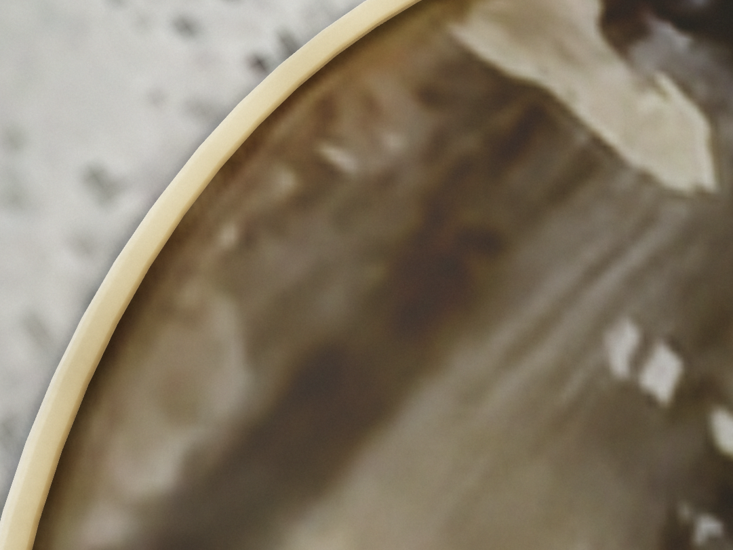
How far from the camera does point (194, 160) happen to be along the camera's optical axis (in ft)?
0.497

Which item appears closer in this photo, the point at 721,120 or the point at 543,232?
the point at 543,232

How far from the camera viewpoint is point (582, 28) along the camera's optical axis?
187 millimetres

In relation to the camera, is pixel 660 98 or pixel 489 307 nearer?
pixel 489 307

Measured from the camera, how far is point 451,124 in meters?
0.172

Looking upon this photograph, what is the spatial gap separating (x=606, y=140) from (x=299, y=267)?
6.7 centimetres

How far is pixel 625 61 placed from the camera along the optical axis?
189 mm

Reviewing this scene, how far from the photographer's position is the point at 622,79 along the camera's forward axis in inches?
7.41

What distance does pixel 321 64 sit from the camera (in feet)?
0.534

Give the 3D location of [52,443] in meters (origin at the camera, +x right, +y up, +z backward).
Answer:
(-0.044, -0.023, -0.137)

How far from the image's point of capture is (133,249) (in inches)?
5.73

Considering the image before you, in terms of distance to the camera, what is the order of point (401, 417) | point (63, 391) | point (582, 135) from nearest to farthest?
point (63, 391) < point (401, 417) < point (582, 135)

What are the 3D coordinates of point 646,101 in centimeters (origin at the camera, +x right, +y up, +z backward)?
(5.4, 3.4, -18.9)

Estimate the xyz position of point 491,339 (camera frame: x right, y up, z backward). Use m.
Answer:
(0.021, -0.011, -0.168)

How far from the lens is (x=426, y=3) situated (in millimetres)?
174

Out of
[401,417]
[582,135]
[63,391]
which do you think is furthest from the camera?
[582,135]

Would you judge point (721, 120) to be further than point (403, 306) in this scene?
Yes

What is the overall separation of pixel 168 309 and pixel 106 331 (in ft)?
0.033

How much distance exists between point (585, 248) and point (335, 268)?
0.160ft

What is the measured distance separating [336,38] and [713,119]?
8.1 centimetres

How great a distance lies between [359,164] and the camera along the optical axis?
0.538ft

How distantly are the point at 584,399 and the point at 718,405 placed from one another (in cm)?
2.9

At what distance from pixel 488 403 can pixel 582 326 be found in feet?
0.078
